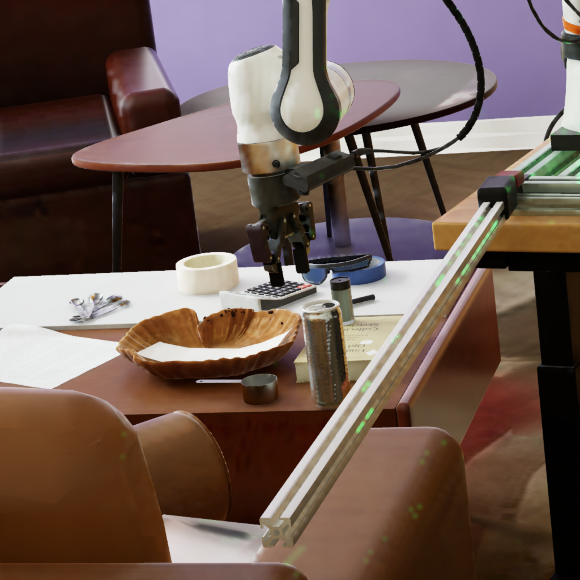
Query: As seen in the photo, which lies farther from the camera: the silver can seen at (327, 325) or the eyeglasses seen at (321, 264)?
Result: When the silver can seen at (327, 325) and the eyeglasses seen at (321, 264) are compared by camera distance, the farther is the eyeglasses.
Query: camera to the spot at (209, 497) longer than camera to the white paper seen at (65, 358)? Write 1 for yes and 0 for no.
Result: 0
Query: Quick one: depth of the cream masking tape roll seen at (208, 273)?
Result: The camera is separated from the cream masking tape roll seen at (208, 273) by 3.70 meters.
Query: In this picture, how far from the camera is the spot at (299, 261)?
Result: As far as I can tell, the spot at (299, 261) is 3.28 meters from the camera.
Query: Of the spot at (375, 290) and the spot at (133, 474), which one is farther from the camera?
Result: Measured from the camera, the farther of the spot at (133, 474) and the spot at (375, 290) is the spot at (375, 290).
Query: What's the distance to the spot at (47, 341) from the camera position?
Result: The camera is separated from the spot at (47, 341) by 3.59 meters.
